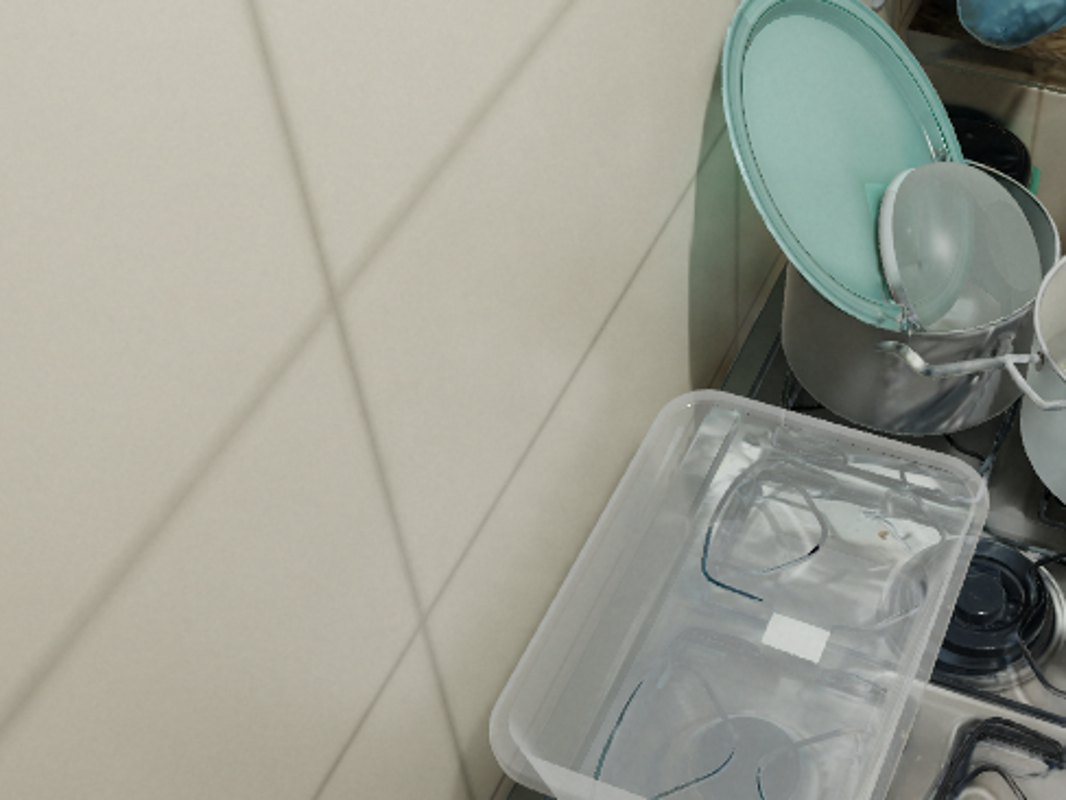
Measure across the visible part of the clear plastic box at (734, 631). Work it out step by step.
Real size ≈ 29.3 cm
Edges: (568, 572), (921, 699)
Size in the image = √((921 − 568)² + (699 − 572)²) = 375 px
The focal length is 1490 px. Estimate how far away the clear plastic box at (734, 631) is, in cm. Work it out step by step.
Distance from the camera = focal length × real size ÷ size in the image = 1490 × 29.3 ÷ 375 = 116.4 cm
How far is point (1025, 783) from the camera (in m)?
1.248
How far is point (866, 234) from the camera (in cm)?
137.0
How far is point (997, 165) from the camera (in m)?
2.010
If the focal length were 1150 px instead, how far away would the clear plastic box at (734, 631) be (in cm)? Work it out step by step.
Distance from the camera = focal length × real size ÷ size in the image = 1150 × 29.3 ÷ 375 = 89.9 cm
